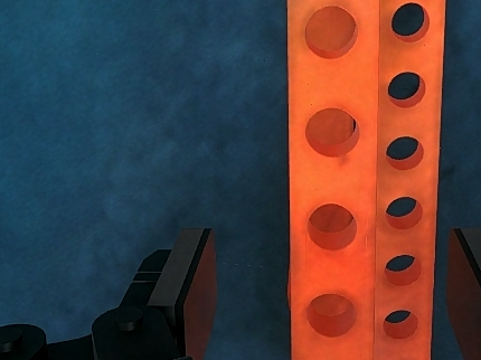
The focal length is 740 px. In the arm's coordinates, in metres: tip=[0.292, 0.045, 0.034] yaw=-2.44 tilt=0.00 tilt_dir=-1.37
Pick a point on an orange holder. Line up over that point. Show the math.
Orange holder: at (342, 338)
Spot straight below the gripper: (325, 124)
Offset right in the image ≈ 0.003 m
Offset up in the image ≈ -0.030 m
Image right, in the arm's axes = (cos(yaw), sin(yaw)) = (cos(-2.44), sin(-2.44)) = (-0.764, -0.645)
Image up, in the arm's axes = (-sin(yaw), cos(yaw)) = (0.645, -0.764)
Move = offset right × image right + offset up × image up = 0.003 × (-0.764, -0.645) + (-0.030) × (0.645, -0.764) = (-0.022, 0.021) m
New position = tip + move = (0.292, 0.045) + (-0.022, 0.021) = (0.270, 0.066) m
Length of the move = √((-0.022)² + 0.021²) = 0.030 m
Lined up already (within 0.02 m)? 0.030 ≥ 0.02, so no
